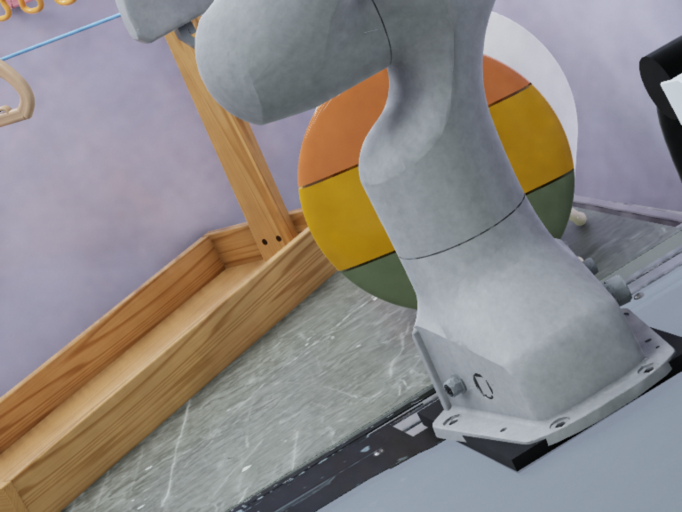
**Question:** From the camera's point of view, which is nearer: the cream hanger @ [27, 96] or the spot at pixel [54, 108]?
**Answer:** I'd say the cream hanger @ [27, 96].

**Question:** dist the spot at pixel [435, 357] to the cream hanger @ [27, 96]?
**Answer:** I'd say 1.5 feet.

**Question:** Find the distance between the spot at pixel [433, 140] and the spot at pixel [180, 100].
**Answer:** Approximately 3.0 feet.

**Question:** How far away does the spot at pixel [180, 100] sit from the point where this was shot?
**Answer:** I'd estimate 8.8 feet.

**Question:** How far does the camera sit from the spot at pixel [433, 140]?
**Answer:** About 5.9 feet.

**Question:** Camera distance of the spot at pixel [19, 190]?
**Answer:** 8.6 feet, roughly.

